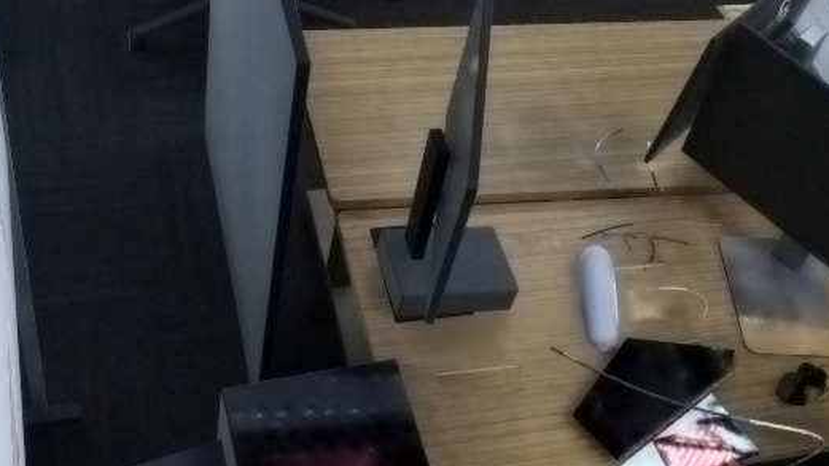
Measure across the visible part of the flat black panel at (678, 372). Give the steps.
Actual size ≈ 21.8 cm
Edges: (608, 364), (723, 378)
Apparent size = sqrt((723 - 608)^2 + (378 - 364)^2) = 116 px
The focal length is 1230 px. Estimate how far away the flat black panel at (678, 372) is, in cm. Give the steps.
Distance from the camera = focal length * actual size / apparent size = 1230 * 21.8 / 116 = 231.2 cm
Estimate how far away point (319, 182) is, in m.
3.360
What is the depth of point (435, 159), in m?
2.019
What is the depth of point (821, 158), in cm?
217.7
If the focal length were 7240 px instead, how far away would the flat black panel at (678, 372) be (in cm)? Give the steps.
Distance from the camera = focal length * actual size / apparent size = 7240 * 21.8 / 116 = 1360.6 cm
